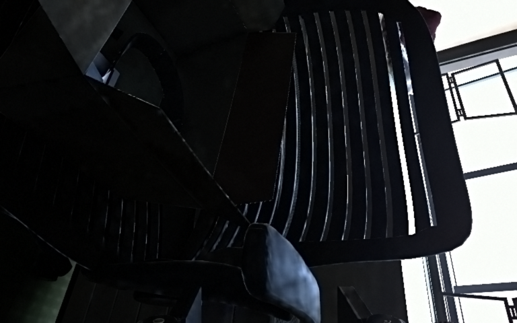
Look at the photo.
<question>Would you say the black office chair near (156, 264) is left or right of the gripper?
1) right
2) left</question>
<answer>2</answer>
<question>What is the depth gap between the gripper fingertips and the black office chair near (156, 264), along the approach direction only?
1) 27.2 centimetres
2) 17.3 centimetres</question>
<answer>1</answer>
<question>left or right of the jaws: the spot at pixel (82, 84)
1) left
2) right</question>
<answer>1</answer>
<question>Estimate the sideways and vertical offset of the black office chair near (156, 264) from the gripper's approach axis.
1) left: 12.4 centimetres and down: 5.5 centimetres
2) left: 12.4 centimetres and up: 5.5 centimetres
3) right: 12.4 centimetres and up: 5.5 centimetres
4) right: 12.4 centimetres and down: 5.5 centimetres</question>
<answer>1</answer>
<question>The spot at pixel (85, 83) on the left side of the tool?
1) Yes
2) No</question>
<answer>1</answer>
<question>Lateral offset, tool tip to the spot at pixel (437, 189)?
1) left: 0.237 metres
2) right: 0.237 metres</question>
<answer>2</answer>
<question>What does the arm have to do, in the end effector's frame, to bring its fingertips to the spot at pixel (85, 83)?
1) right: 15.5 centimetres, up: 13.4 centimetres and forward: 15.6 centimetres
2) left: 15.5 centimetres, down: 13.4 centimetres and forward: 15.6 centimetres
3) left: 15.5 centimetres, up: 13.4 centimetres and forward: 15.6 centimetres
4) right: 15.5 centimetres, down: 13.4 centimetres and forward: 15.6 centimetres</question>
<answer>3</answer>
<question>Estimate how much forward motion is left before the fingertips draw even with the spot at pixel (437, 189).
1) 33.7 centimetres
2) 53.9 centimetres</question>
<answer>1</answer>
